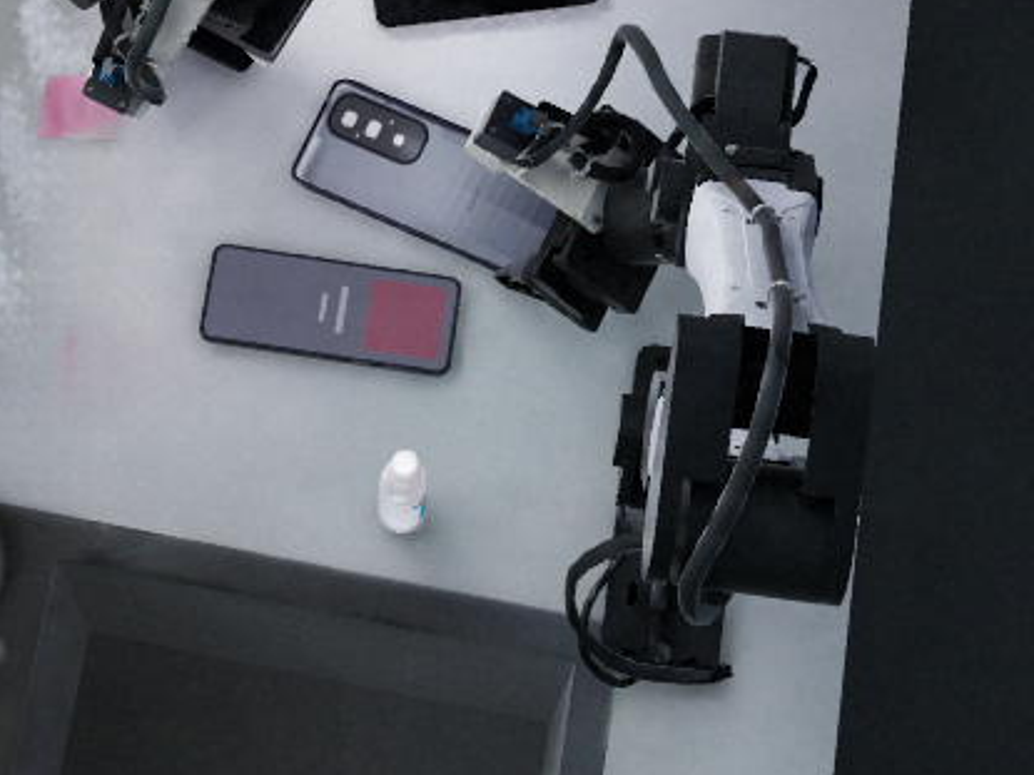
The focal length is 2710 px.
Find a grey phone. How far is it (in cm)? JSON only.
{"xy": [280, 297], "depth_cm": 166.8}
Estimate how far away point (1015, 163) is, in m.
2.585
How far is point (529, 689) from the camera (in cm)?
170.7
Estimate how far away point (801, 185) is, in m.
1.404
